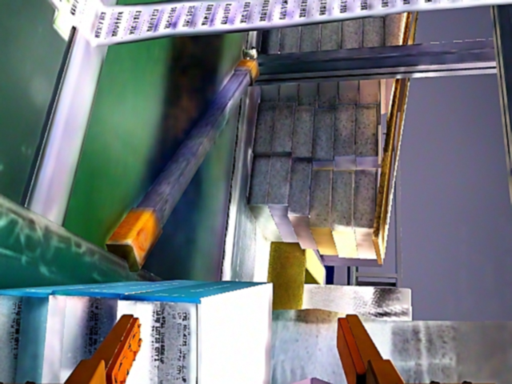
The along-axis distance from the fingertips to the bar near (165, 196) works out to 30.4 cm.
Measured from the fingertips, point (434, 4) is 27.4 cm away.
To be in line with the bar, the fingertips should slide 8.3 cm to the left.
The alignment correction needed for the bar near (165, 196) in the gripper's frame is 8.3 cm to the left and 2.5 cm down.
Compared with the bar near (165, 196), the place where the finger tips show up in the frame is lower.
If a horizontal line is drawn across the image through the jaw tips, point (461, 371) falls below it.
